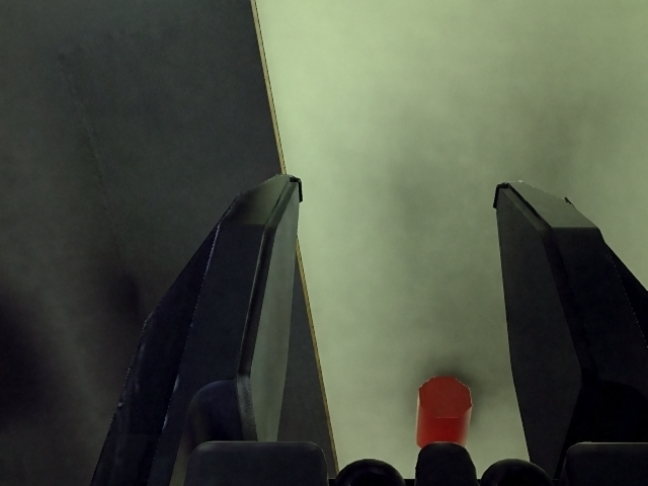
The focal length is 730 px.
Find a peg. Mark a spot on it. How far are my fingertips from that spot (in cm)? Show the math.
Where the fingertips would meet: at (388, 206), depth ≈ 12.6 cm
Peg: at (449, 393), depth ≈ 21.4 cm
Forward = object depth - fingertip depth = 21.4 - 12.6 = 8.8 cm
Right of the fingertips ≈ 2.5 cm
Down from the fingertips ≈ 5.0 cm
Straight-line distance = √(forward² + right² + down²) = √(8.8² + 2.5² + 5.0²) = 10.4 cm
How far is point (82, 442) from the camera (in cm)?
127.8
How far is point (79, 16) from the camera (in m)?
0.940
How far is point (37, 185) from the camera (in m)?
1.053
